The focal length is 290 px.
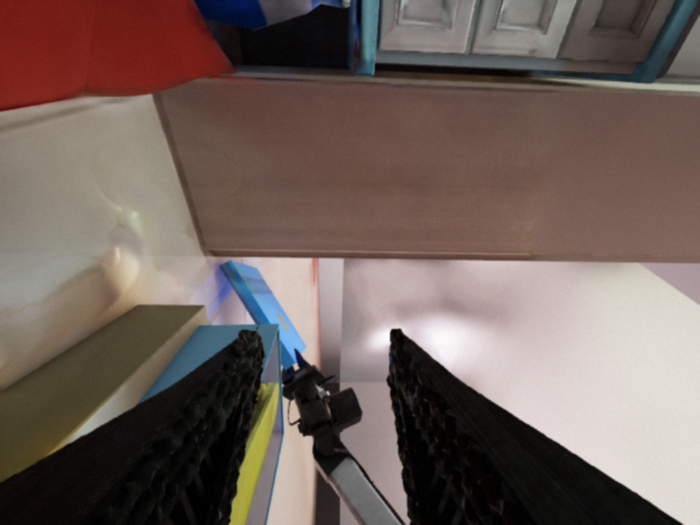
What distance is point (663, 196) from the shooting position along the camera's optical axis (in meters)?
0.58

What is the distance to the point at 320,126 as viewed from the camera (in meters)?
0.48

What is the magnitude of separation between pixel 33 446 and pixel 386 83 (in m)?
0.55

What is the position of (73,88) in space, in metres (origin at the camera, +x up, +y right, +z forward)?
(0.185, -0.295, 0.310)

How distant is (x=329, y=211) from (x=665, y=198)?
0.67 metres

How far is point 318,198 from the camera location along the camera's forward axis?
55.8 cm

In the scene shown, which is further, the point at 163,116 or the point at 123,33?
the point at 163,116

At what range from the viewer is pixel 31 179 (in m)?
0.27

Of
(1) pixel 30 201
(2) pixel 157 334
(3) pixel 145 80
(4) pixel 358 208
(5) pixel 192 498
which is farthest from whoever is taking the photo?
(4) pixel 358 208

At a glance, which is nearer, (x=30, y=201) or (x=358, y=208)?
(x=30, y=201)

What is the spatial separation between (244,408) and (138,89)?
44.6 cm

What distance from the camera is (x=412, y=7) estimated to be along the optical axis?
44.2 centimetres

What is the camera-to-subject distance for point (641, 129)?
501 millimetres

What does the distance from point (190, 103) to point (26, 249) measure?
30.7cm

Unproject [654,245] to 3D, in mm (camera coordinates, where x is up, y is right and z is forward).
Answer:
(38, 681, 649)

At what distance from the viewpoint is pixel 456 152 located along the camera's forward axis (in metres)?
0.52

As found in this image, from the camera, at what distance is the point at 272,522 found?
1368 mm
